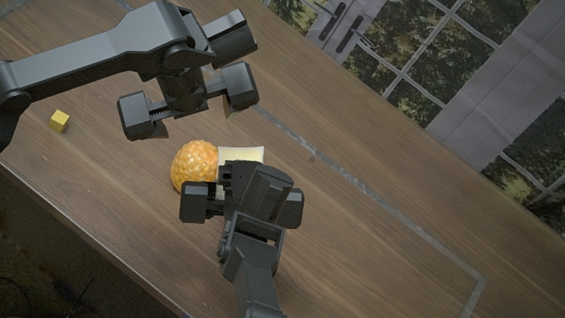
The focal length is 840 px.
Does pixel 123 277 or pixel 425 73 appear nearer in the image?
pixel 425 73

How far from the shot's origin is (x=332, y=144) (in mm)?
1720

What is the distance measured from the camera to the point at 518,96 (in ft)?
5.582

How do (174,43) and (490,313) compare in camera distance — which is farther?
(490,313)

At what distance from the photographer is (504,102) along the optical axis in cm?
172.5

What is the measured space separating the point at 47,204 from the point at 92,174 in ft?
0.321

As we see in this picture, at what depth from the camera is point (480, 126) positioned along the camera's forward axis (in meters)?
1.783

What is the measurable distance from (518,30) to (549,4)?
81 mm

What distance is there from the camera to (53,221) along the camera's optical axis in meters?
2.352

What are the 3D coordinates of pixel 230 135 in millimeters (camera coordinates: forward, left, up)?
(1624, 100, 46)

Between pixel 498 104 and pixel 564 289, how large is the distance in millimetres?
411

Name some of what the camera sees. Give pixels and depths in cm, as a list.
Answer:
- yellow block (60, 122): 145.1 cm

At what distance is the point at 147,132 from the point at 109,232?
33.7 centimetres

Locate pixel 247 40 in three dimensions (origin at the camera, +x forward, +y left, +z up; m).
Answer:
(1.033, 0.043, 0.147)

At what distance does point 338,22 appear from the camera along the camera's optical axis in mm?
1804

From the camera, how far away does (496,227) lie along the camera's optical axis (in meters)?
1.774

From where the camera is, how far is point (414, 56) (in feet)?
5.782

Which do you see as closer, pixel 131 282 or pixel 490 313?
pixel 490 313
